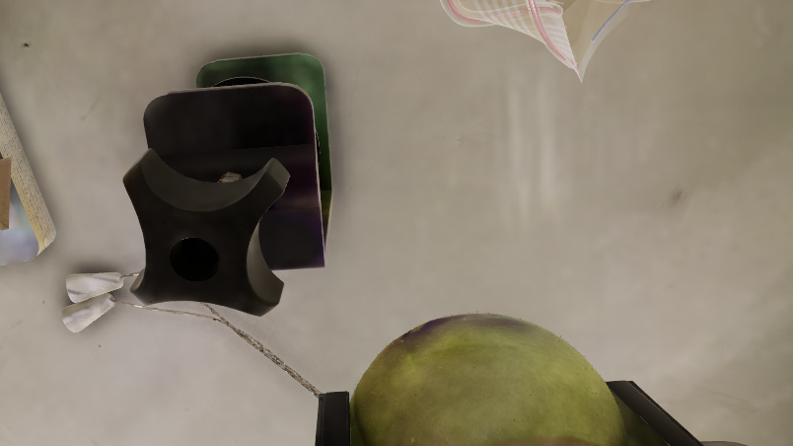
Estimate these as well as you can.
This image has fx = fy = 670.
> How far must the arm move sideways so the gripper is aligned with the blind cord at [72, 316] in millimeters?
left 142 millimeters
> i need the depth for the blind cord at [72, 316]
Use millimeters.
about 277 millimeters
